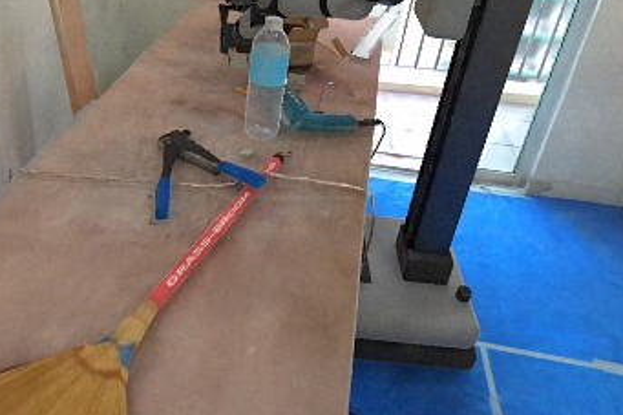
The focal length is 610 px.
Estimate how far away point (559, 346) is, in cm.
183.4
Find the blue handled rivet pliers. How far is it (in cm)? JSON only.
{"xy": [209, 161], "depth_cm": 114.1}
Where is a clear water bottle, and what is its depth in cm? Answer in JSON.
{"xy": [271, 95], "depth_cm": 122.1}
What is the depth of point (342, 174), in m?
1.204
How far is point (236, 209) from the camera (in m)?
1.032
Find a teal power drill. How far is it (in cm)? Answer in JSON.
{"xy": [333, 123], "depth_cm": 130.9}
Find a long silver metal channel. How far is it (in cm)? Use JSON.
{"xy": [364, 42], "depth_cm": 182.4}
